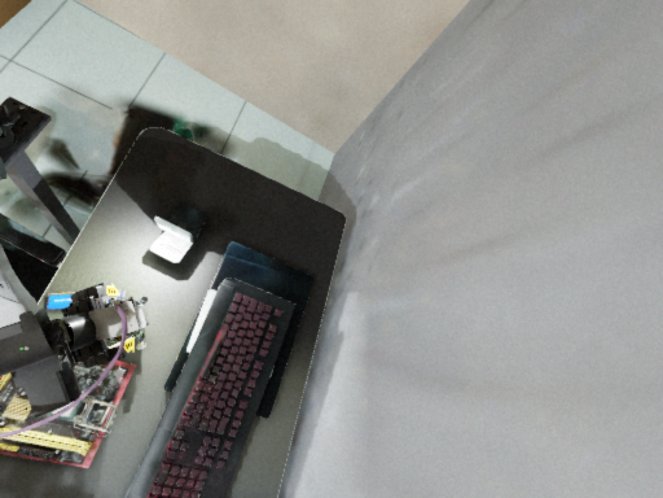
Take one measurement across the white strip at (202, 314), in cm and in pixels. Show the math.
True size: about 14.7 cm
Edge pixels: (188, 351), (213, 289)
Apparent size = sqrt((213 - 188)^2 + (351 - 289)^2) = 67 px
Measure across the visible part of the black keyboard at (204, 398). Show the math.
True size: about 18.6 cm
Edge pixels: (175, 385), (253, 420)
Apparent size = sqrt((253 - 175)^2 + (420 - 385)^2) = 85 px
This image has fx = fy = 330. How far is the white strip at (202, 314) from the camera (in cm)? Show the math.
Depth = focal length * true size / apparent size = 330 * 14.7 / 67 = 72.4 cm
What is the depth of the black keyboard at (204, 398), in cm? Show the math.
Depth = focal length * true size / apparent size = 330 * 18.6 / 85 = 72.2 cm
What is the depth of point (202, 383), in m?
0.704
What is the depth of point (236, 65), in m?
1.691
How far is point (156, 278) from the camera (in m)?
0.772
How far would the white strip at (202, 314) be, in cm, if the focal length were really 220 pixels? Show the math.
Depth = focal length * true size / apparent size = 220 * 14.7 / 67 = 48.3 cm
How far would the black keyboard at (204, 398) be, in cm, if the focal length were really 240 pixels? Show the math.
Depth = focal length * true size / apparent size = 240 * 18.6 / 85 = 52.5 cm
